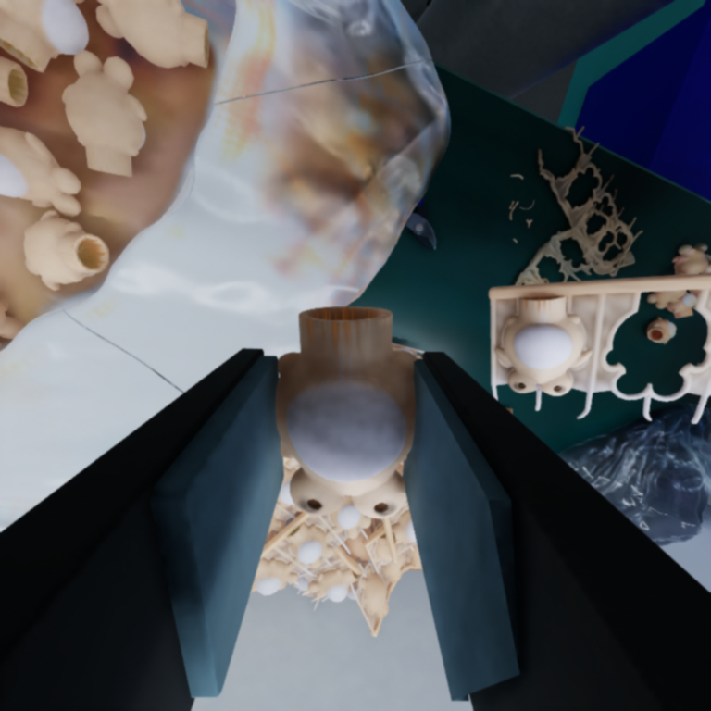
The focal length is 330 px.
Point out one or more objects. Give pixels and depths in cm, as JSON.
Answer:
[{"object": "figurine", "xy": [689, 255], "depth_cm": 41.7}]

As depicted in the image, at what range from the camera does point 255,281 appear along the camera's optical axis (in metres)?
0.177

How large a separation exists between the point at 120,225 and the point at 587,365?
0.237m

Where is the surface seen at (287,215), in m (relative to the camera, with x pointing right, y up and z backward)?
(-0.036, 0.073, -0.173)

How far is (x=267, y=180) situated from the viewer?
16.2cm

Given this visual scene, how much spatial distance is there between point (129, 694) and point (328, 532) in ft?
0.927

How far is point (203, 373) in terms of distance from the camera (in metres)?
0.175

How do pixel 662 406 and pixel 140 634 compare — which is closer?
pixel 140 634

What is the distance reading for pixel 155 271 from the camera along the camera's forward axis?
16.0 cm

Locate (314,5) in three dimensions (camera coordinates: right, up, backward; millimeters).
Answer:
(-18, 157, -148)

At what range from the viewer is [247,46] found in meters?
0.145

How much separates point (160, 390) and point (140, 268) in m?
0.060

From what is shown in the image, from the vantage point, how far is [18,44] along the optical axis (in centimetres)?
13.1

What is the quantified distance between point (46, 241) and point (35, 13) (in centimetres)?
8.5

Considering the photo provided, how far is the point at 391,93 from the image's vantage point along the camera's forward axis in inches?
6.76

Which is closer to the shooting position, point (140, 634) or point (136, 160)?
point (140, 634)

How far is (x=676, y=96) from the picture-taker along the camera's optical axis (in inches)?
29.60

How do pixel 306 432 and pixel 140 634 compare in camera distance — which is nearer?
pixel 140 634
